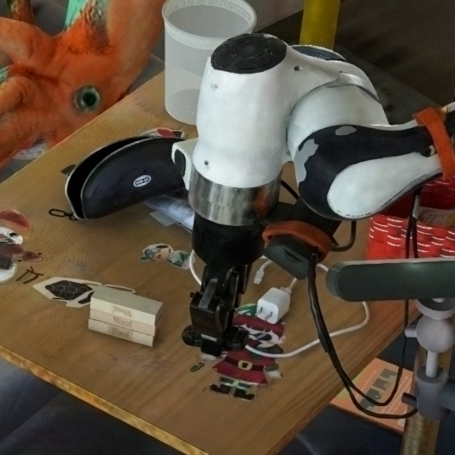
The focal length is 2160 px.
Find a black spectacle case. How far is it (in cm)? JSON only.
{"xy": [114, 178], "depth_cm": 248.1}
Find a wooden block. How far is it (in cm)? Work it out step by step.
Location: (105, 298)
Edges: (91, 295), (160, 314)
Size in pixels = √((160 − 91)² + (314 − 295)²) = 72 px
True size ≈ 7.8 cm
Distance = focal length × true size ÷ size in pixels = 2160 × 7.8 ÷ 72 = 234.0 cm
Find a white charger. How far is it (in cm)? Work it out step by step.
Location: (279, 299)
Edges: (269, 323), (277, 288)
Size in pixels = √((277 − 269)² + (323 − 288)²) = 36 px
True size ≈ 4.0 cm
Distance = focal length × true size ÷ size in pixels = 2160 × 4.0 ÷ 36 = 240.0 cm
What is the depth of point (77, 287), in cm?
242.1
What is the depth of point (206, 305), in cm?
213.5
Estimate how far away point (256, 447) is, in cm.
222.6
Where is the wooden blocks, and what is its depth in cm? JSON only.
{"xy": [139, 325], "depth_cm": 233.6}
